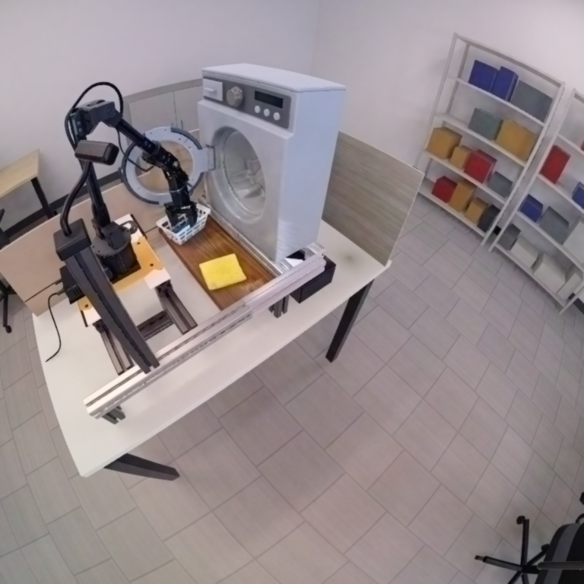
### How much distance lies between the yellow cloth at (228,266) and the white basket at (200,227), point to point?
Around 0.192m

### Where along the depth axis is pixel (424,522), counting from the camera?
Around 1.017m

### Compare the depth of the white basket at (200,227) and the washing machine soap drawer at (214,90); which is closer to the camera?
The washing machine soap drawer

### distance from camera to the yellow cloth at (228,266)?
Around 0.777m

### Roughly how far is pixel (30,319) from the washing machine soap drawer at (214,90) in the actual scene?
Around 2.055m

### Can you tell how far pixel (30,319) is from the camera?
Around 1.491m

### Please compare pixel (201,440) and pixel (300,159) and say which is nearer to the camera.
Pixel (300,159)

